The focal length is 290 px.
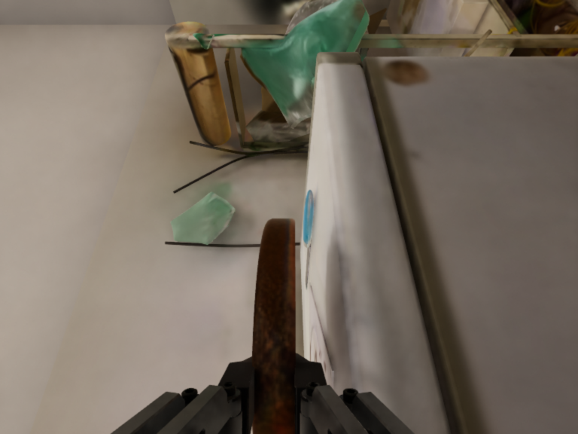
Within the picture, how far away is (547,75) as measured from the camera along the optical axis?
327 millimetres

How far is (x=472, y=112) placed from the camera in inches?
11.55

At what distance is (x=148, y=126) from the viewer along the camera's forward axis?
108.8 cm

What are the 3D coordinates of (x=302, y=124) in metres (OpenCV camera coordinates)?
(0.043, -0.298, 0.946)

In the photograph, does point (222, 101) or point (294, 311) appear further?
point (222, 101)

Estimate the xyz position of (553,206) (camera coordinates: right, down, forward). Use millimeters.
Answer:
(212, -9, 235)

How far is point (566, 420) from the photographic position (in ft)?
0.528

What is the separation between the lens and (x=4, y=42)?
136.0 centimetres

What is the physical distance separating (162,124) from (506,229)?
1138 millimetres

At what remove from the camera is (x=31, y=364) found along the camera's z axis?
2.268ft

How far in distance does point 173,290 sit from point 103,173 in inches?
19.76

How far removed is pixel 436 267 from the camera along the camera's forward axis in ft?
0.679

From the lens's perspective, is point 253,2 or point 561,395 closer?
point 561,395

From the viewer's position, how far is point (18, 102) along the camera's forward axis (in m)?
1.152

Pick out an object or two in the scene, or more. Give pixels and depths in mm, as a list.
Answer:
- white square board (316, 342): 357 mm
- blue handled knife (306, 233): 422 mm

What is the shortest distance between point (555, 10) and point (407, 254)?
3.585ft

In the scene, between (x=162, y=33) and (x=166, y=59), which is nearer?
(x=166, y=59)

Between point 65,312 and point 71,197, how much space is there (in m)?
0.372
